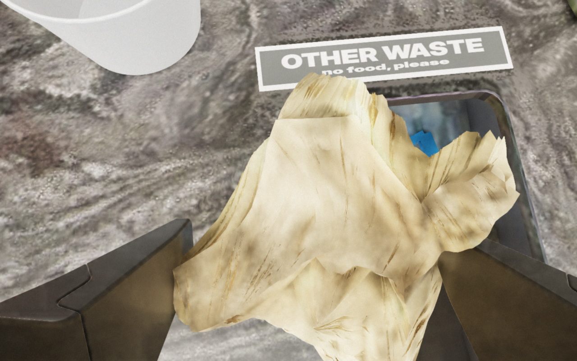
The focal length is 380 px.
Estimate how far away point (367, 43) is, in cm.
27.3
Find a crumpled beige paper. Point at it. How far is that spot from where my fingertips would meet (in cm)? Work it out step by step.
Where the fingertips would meet: pixel (308, 238), depth ≈ 11.2 cm
Crumpled beige paper: pixel (344, 244), depth ≈ 8.8 cm
Forward = object depth - fingertip depth = 8.8 - 11.2 = -2.4 cm
Right of the fingertips ≈ 0.7 cm
Down from the fingertips ≈ -0.2 cm
Distance = √(forward² + right² + down²) = √((-2.4)² + 0.7² + (-0.2)²) = 2.5 cm
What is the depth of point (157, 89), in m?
0.262
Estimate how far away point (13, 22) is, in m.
0.272
